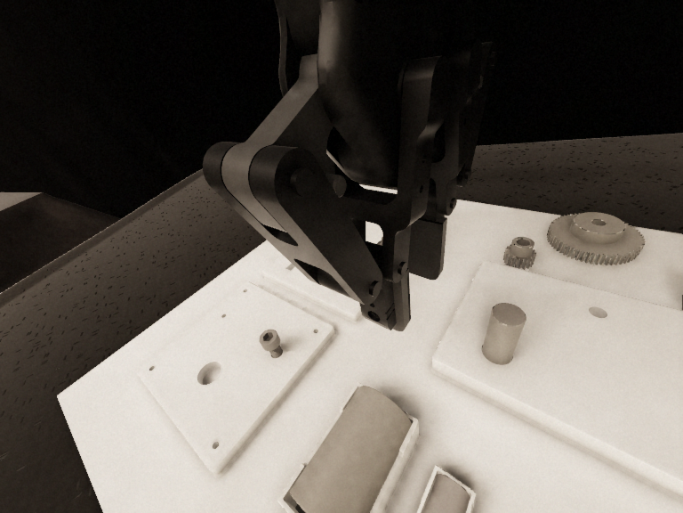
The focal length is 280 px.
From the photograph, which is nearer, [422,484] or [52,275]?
[422,484]

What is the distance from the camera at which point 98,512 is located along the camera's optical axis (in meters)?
0.158

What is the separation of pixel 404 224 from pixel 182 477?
0.620ft

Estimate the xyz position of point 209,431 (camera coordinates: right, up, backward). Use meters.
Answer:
(-0.080, -0.105, -0.169)

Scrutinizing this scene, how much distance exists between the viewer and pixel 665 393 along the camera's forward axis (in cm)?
13.9

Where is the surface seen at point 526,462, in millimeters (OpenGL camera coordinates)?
(91, -102, -138)

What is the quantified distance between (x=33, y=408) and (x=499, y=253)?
0.405 metres

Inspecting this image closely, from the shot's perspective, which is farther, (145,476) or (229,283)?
(229,283)

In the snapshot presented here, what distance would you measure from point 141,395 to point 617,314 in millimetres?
327

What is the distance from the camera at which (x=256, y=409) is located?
0.174 metres

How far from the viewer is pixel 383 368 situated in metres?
0.189

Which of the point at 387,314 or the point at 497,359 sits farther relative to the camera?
the point at 497,359

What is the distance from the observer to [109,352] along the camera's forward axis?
0.822ft

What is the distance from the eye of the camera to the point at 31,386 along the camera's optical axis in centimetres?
23.7

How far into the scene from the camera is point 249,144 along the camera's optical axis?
5.6cm

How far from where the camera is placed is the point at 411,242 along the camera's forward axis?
0.149 meters

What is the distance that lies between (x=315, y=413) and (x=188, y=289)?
20.5 cm
